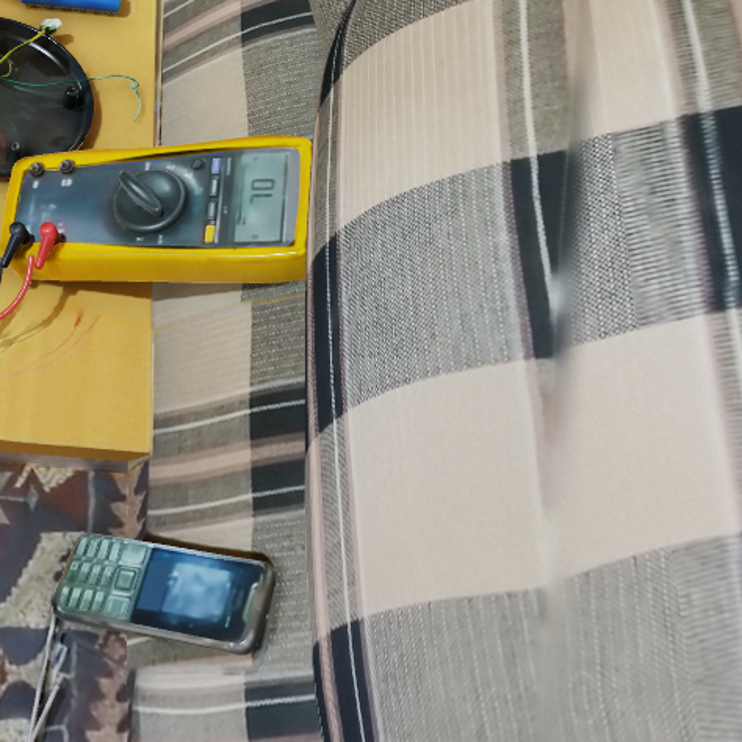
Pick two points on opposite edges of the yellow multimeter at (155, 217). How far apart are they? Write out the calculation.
Real size: about 8.0 cm
Edges: (155, 147), (155, 281)
Size in the image = 281 - 147 = 134 px
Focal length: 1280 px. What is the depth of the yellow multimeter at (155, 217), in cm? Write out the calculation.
Depth = focal length * real size / size in the image = 1280 * 8.0 / 134 = 76.4 cm
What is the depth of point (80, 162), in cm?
75.2
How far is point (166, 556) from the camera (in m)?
0.684
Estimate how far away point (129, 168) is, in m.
0.749
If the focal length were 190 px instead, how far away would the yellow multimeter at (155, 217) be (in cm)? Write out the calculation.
Depth = focal length * real size / size in the image = 190 * 8.0 / 134 = 11.3 cm
